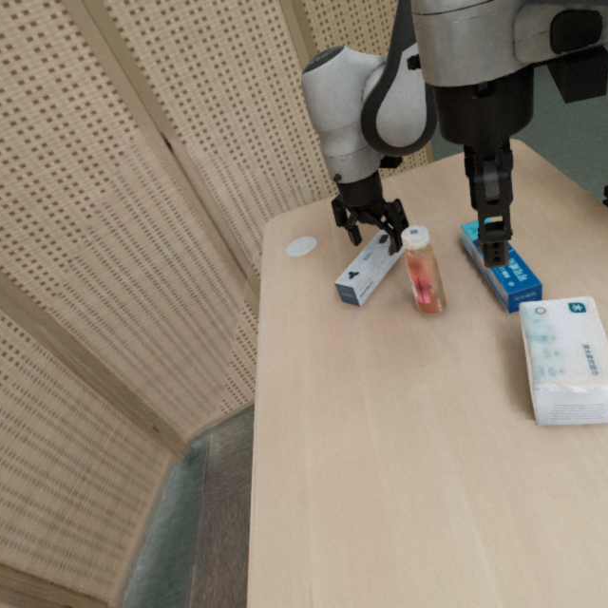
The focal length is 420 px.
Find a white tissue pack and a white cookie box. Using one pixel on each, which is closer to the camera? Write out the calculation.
White tissue pack: at (580, 345), depth ≈ 50.3 cm
White cookie box: at (381, 248), depth ≈ 80.8 cm
Compare the depths: 50.3 < 80.8
Answer: white tissue pack
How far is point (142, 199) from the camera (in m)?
1.061
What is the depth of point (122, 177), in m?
1.015
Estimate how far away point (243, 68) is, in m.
1.078
